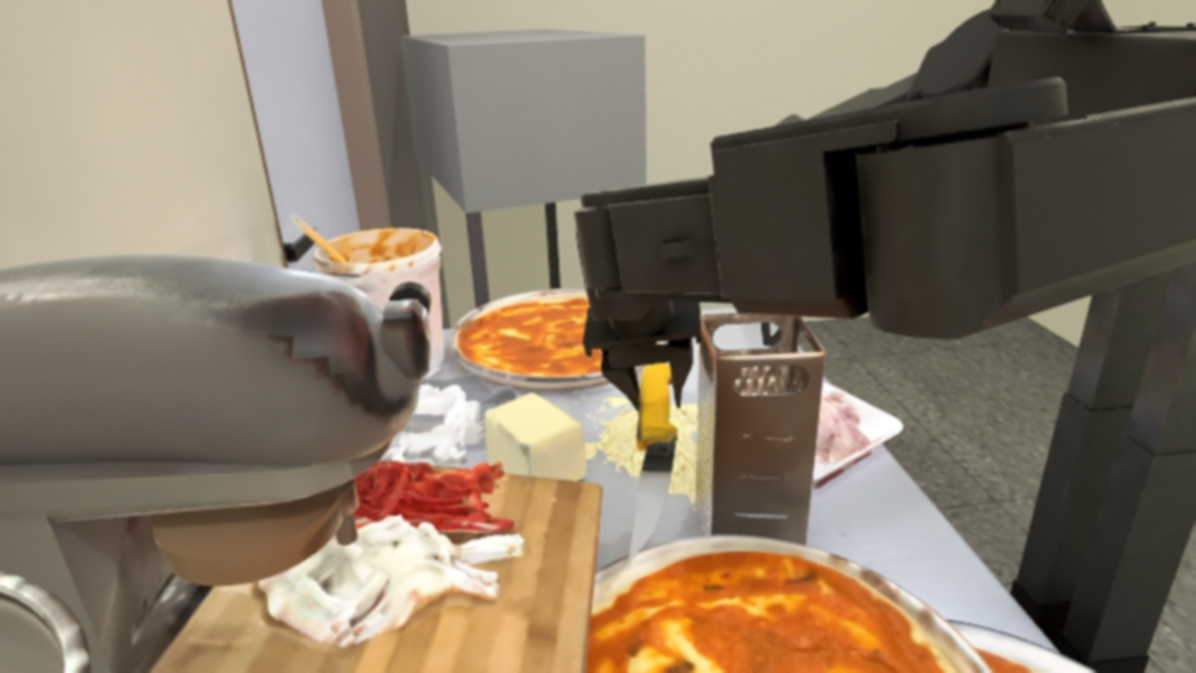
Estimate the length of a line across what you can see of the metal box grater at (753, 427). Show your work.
True size ≈ 12.1 cm
Opposite edges: (697, 424), (817, 431)
Apparent size = √((817 − 697)² + (431 − 424)²) = 120 px
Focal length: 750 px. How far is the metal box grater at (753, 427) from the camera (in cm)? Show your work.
Depth = focal length × true size / apparent size = 750 × 12.1 / 120 = 75.6 cm
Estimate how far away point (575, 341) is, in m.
1.175
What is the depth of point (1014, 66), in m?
0.753
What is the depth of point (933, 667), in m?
0.553
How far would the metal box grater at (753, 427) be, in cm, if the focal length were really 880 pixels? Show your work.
Depth = focal length × true size / apparent size = 880 × 12.1 / 120 = 88.7 cm
